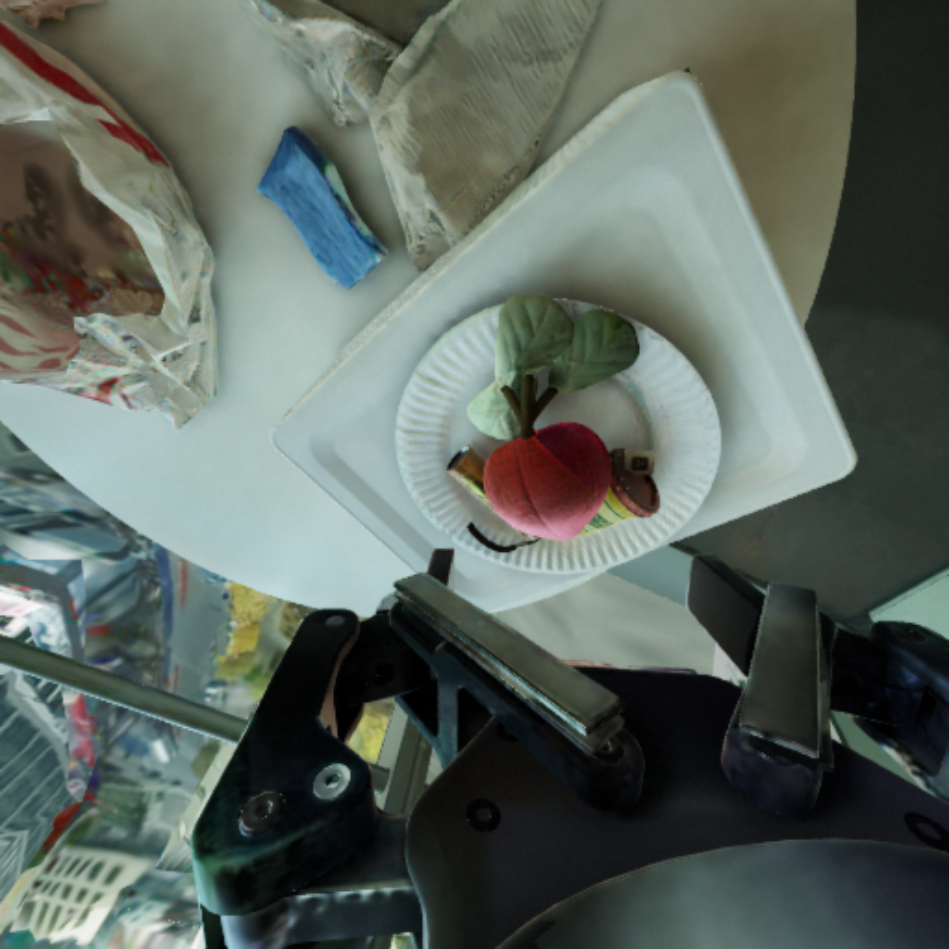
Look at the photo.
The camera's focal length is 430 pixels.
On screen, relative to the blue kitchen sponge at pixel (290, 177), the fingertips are lower.
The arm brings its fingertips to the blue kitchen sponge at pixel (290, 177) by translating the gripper 200 millimetres left, 229 millimetres up and 255 millimetres forward.
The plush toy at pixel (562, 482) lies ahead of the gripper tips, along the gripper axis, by 71 millimetres.
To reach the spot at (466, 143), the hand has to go left.
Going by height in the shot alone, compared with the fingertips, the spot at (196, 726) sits lower.
